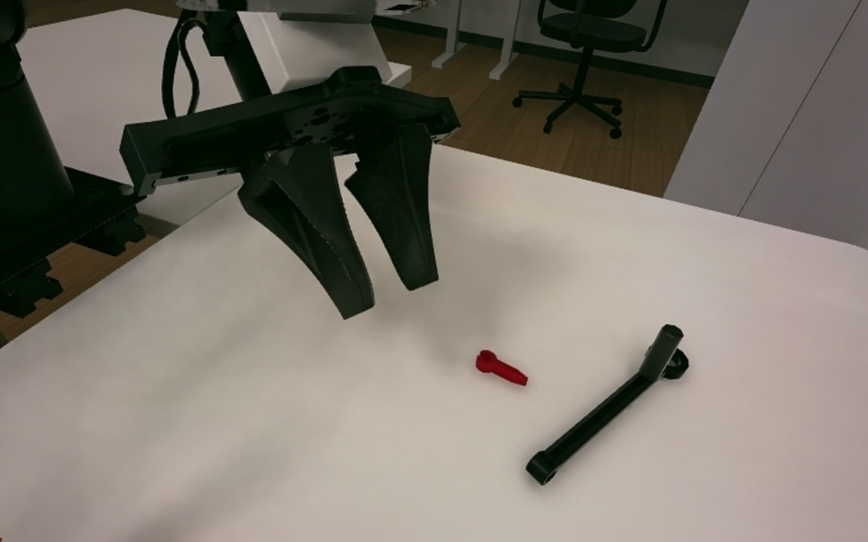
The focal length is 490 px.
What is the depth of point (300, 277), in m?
0.371
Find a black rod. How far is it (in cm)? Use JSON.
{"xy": [537, 465], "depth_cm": 25.3}
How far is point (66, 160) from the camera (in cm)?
48.3
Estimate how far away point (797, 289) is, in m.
0.414
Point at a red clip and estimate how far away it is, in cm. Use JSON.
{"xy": [484, 363], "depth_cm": 31.0}
